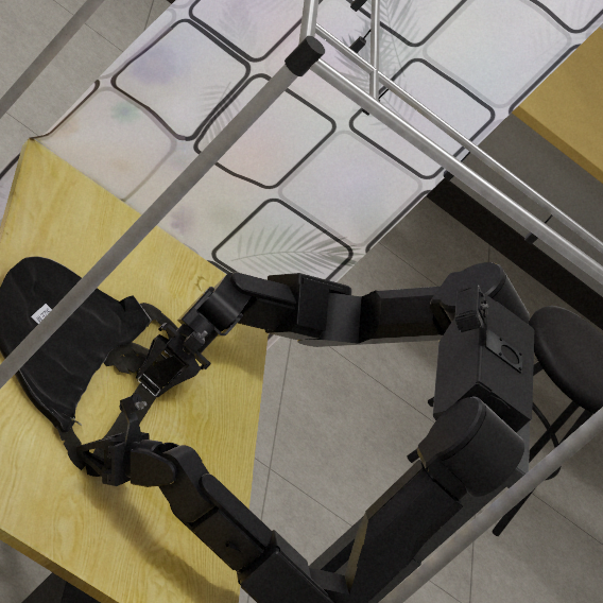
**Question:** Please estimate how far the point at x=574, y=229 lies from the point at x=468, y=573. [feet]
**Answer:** Roughly 9.0 ft.

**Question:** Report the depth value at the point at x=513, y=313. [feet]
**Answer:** Roughly 14.1 ft.

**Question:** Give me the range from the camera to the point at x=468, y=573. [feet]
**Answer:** Roughly 20.2 ft.

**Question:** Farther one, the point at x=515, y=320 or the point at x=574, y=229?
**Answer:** The point at x=515, y=320.

